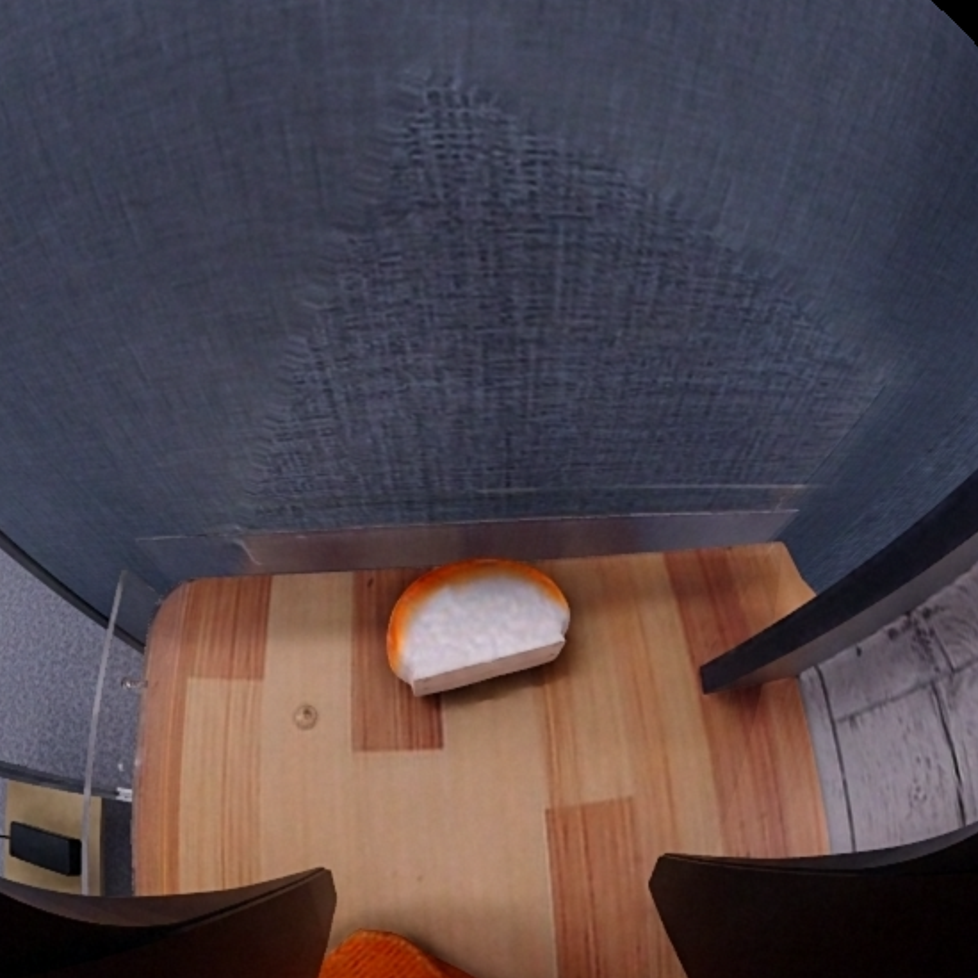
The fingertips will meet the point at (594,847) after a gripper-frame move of 36 millimetres to the right, 31 millimetres down and 37 millimetres forward.
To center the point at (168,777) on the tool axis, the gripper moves 108 millimetres to the left and 18 millimetres down.
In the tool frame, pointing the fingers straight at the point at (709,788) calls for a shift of 79 millimetres to the right and 21 millimetres down.
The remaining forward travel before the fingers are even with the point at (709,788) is 47 millimetres.
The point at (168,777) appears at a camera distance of 140 millimetres.
